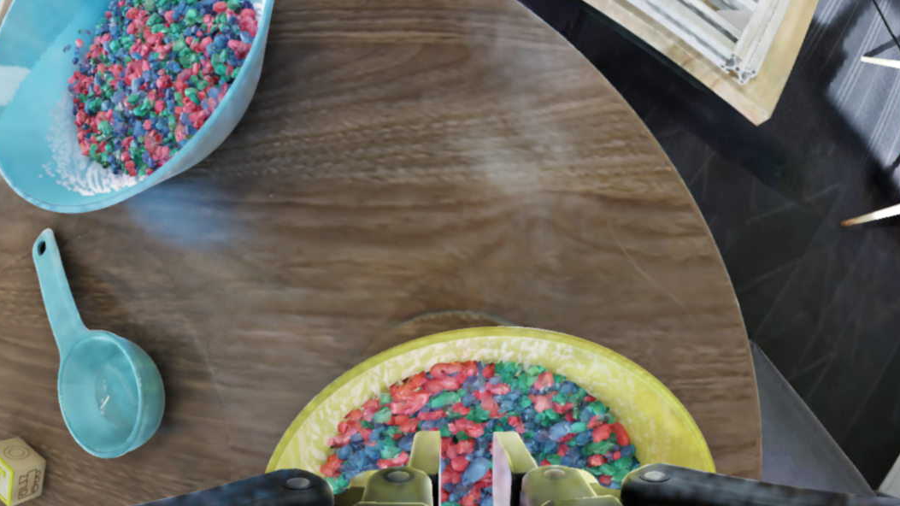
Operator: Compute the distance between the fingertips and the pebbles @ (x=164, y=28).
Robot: Estimated at 0.256m.
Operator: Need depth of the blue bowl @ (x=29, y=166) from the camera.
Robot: The camera is 0.194m from the blue bowl @ (x=29, y=166).
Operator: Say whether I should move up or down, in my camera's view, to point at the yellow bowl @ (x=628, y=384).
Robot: Should be up.
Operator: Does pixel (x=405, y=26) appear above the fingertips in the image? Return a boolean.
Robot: True.
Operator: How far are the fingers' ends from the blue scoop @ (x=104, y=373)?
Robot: Distance is 0.212m.
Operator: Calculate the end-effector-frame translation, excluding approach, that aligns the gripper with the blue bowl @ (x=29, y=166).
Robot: 0.210m left and 0.101m up, roughly.
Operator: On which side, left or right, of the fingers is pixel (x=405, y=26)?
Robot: left
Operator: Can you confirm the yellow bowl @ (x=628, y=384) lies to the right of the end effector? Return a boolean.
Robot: True
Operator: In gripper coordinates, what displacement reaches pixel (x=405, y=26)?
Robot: In gripper coordinates, the offset from the fingertips to pixel (x=405, y=26) is 0.026m left, 0.182m up and 0.101m forward.
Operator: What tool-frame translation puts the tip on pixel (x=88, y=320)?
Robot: 0.206m left, 0.024m up and 0.104m forward from the fingertips.
